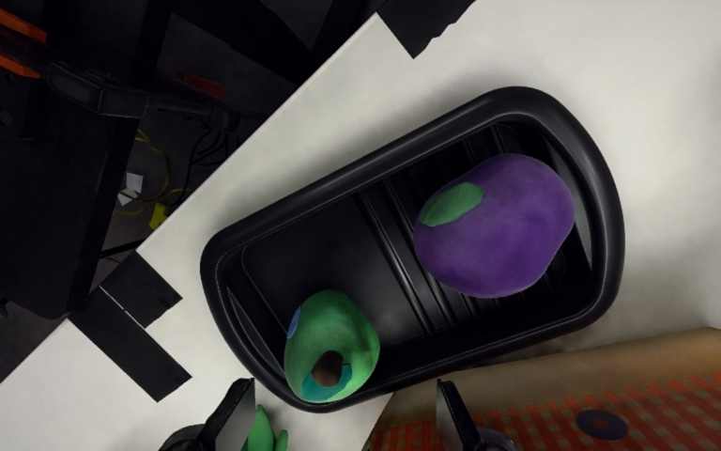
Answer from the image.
(1) Along the approach direction, how far is the point at [23, 371] past the fingertips? Round it.
Solution: 12 cm
(2) Looking at this photo, what's the depth of the green pear plushie at [323, 346]? Round it.
Solution: 16 cm
(3) How far in the gripper's pointing direction does the point at [591, 221] lie beyond the fingertips? Round it.
Solution: 2 cm
